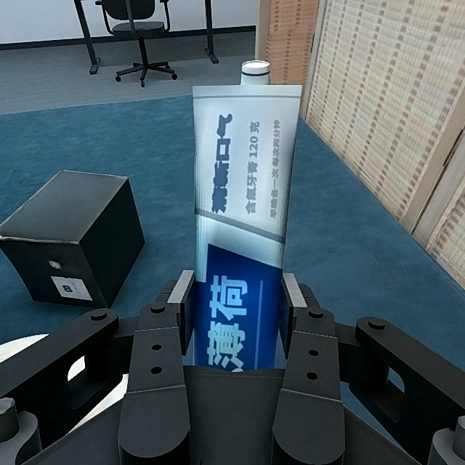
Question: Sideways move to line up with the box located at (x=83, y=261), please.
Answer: I need to move sideways to line up with the box located at (x=83, y=261), and the move is 141 mm to the left.

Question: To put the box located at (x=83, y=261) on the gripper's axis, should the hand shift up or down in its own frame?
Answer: In the gripper's frame, pointing straight at the box located at (x=83, y=261) requires the gripper to move down.

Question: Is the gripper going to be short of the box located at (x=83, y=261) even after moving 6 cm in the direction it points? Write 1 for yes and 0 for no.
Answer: 1

